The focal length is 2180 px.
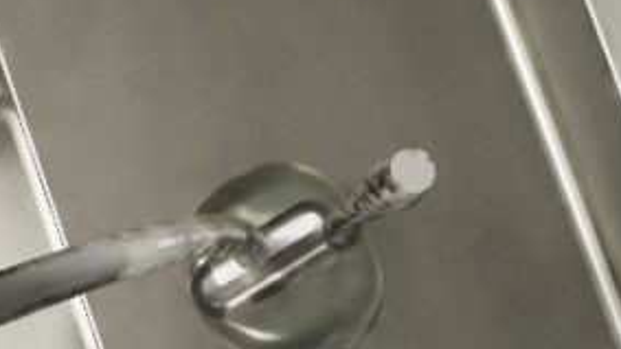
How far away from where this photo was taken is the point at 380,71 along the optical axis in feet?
1.923

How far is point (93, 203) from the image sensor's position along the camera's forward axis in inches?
22.98

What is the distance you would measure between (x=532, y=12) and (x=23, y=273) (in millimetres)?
248

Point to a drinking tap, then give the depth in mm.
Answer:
(260,273), 495 mm

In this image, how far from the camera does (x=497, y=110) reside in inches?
23.01

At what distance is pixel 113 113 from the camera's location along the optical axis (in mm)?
586

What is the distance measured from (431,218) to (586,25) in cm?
10.6

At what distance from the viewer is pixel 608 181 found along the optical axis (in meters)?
0.539

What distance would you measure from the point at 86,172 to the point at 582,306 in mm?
137

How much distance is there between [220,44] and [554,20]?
99mm

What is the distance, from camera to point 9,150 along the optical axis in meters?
0.750

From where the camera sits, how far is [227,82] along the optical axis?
1.925ft

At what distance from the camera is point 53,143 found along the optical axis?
586 millimetres

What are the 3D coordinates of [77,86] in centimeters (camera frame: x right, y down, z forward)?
(-6.3, -2.4, 58.7)

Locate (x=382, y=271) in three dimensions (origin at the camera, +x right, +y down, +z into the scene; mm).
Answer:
(19, 26, 581)
